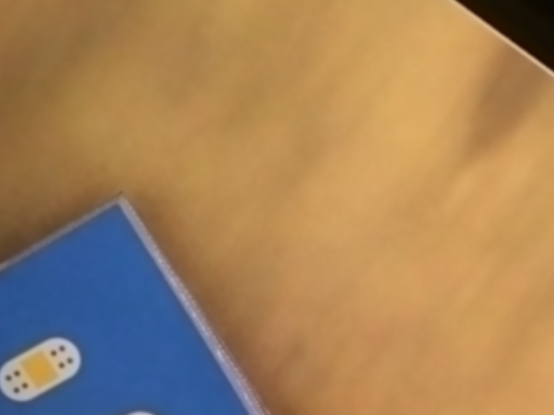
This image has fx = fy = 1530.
**Question:** the depth at pixel column 151, row 218 in m?
**Answer:** approximately 0.33 m

**Question:** So is pixel column 411, row 51 further from the camera than 0.71 m, would you say? Reply YES or NO.
**Answer:** NO

**Question:** Compute the depth of pixel column 353, row 242 in camera coordinates. Measure in m.
**Answer:** approximately 0.33 m

**Question:** camera to pixel column 248, row 265 distance pls
Measure in m.
**Answer:** approximately 0.33 m

**Question:** What's the depth of pixel column 90, row 414 in this frame in m?
**Answer:** approximately 0.29 m

**Question:** How far does the camera sit from pixel column 312, row 247 in m?
**Answer:** approximately 0.33 m

**Question:** i need the depth for pixel column 151, row 354
Measure in m.
**Answer:** approximately 0.29 m

